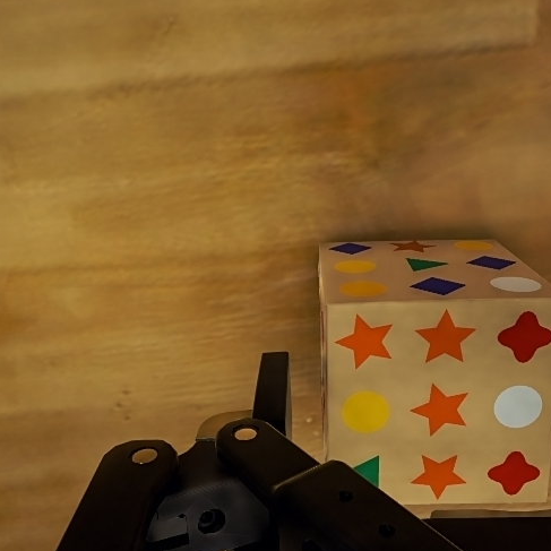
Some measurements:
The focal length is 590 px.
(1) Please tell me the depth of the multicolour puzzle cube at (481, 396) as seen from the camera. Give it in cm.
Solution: approximately 14.2 centimetres
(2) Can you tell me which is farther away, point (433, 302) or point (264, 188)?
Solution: point (264, 188)
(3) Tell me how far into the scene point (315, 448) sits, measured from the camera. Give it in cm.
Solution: approximately 21.4 centimetres
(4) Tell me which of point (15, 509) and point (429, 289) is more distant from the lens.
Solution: point (15, 509)
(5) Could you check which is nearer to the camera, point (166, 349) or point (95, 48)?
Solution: point (95, 48)
